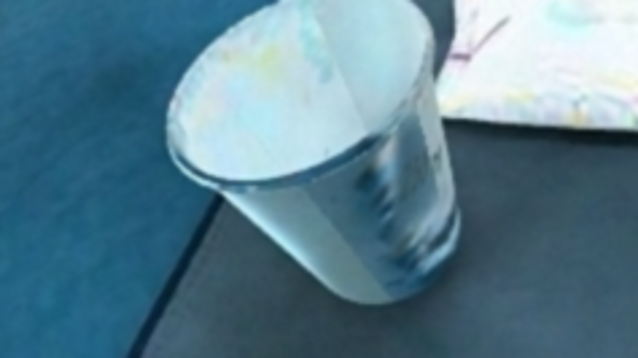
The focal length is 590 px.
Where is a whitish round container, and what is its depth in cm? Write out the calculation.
Pixel: (316, 84)
Edge pixels: (229, 32), (460, 216)
Size in the image = sqrt((460 - 229)**2 + (216 - 32)**2) = 295 px
Actual size ~ 9.9 cm
Depth = focal length * actual size / size in the image = 590 * 9.9 / 295 = 19.8 cm
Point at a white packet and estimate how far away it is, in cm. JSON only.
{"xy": [572, 49], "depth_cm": 23.2}
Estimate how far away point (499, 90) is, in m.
0.238
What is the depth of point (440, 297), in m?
0.200
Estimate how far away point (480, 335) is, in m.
0.187
